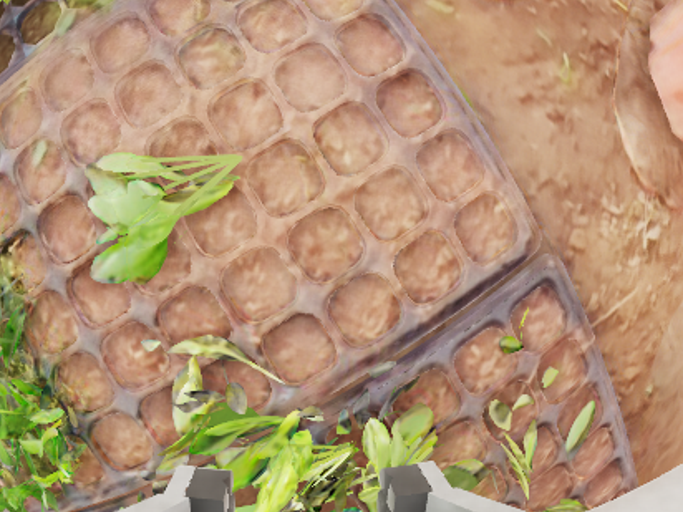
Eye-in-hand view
- Depth estimate for the point at [125, 90], please.
A) 7.9 inches
B) 4.3 inches
- A
- Give the 3D distance separating the point at [224, 265] and the long thin leaf at pixel [229, 353].
A) 1.9 inches
B) 0.9 inches
C) 0.4 inches
- A
- How far from the camera would you say the green cutting at pixel [148, 244] is?
A) 3.8 inches
B) 7.7 inches
C) 1.9 inches
- B
